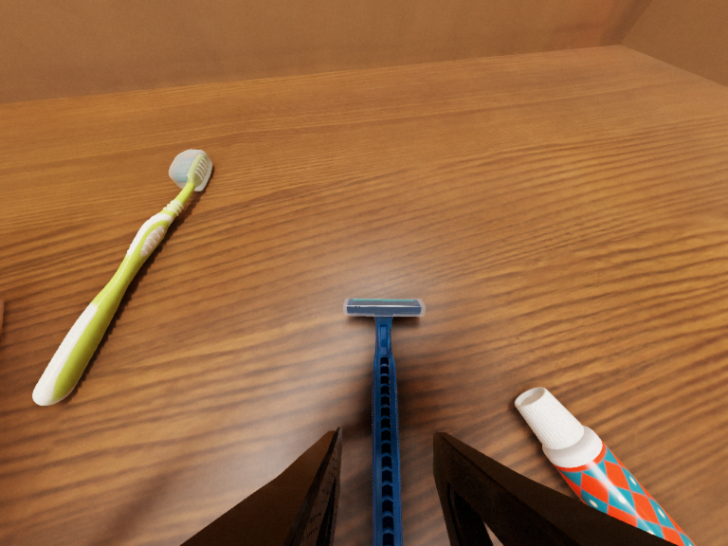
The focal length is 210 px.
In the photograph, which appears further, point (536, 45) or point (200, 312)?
point (536, 45)

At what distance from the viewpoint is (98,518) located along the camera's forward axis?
3.40 inches

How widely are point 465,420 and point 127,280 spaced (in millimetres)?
208

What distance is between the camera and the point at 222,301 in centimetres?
13.2

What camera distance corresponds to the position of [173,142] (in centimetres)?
21.6

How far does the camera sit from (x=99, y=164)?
0.648ft

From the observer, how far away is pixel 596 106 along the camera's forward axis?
263 millimetres

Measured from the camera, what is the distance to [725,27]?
0.29m

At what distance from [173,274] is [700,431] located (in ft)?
0.99

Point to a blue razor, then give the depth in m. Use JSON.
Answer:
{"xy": [389, 530], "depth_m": 0.079}

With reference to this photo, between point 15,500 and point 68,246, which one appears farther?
point 68,246

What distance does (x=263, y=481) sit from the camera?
9.2cm

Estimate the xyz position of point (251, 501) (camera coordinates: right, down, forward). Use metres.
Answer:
(-0.017, 0.034, 0.032)

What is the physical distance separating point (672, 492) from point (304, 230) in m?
0.23

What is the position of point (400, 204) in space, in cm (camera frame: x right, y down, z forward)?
(3.0, -5.7, 17.6)

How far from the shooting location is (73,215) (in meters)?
0.17

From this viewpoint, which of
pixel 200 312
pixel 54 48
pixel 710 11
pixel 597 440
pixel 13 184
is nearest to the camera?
pixel 597 440

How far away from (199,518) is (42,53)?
46.2 cm

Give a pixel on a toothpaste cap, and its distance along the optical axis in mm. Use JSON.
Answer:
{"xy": [560, 434], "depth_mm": 86}

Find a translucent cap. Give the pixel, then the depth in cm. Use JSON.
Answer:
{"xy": [185, 164], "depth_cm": 16.9}
